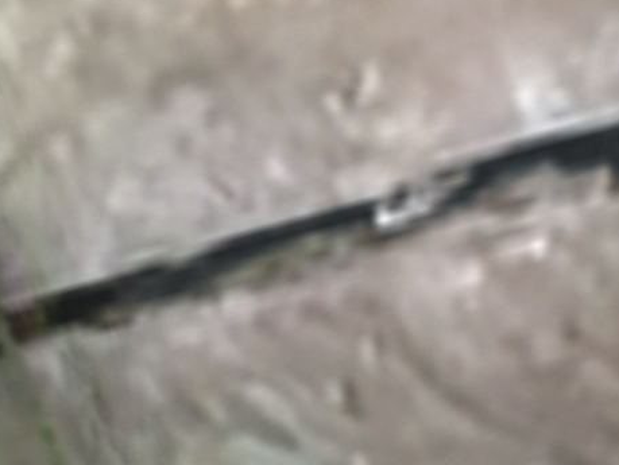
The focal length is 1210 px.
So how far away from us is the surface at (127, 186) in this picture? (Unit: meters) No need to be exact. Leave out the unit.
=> 0.28
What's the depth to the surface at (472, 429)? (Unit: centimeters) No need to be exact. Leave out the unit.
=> 30
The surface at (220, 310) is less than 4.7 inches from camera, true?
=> no
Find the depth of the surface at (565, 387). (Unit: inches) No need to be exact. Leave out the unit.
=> 11
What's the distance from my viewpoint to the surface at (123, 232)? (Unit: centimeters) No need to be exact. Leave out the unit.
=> 29
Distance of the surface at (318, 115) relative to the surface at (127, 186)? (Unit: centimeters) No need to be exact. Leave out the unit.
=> 5
